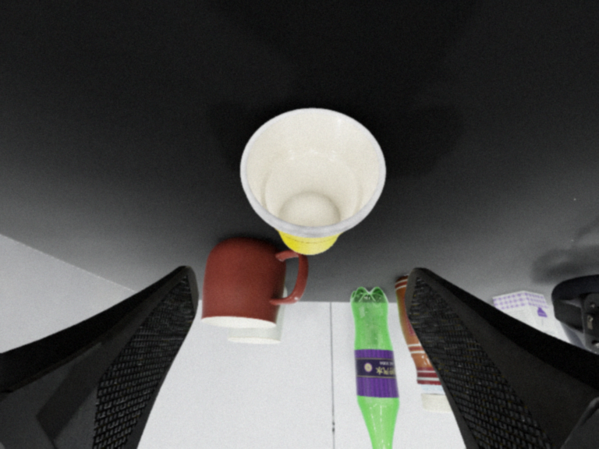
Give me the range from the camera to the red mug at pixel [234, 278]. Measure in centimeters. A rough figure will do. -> Looks like 26 cm.
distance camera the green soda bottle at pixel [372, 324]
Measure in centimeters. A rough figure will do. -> The green soda bottle at pixel [372, 324] sits about 42 cm away.
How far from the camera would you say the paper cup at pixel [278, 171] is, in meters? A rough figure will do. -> Its depth is about 0.18 m.
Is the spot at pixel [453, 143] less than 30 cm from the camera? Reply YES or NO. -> YES.
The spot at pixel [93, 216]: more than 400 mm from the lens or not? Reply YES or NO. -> NO.
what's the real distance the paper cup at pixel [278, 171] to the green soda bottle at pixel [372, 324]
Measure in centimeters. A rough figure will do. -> Just about 33 cm.
